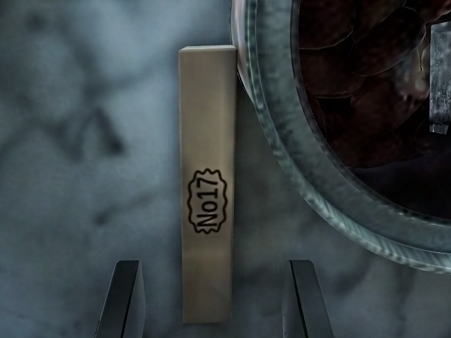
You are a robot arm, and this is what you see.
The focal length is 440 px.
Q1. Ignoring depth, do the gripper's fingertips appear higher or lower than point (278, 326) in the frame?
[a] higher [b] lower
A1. a

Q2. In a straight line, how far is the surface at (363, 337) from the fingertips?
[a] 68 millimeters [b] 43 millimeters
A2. a

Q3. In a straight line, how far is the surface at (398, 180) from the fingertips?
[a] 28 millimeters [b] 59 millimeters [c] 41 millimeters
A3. b

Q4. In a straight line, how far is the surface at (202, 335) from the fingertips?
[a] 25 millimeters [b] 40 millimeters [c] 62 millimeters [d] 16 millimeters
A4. b

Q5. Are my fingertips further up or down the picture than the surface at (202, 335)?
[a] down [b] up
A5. b

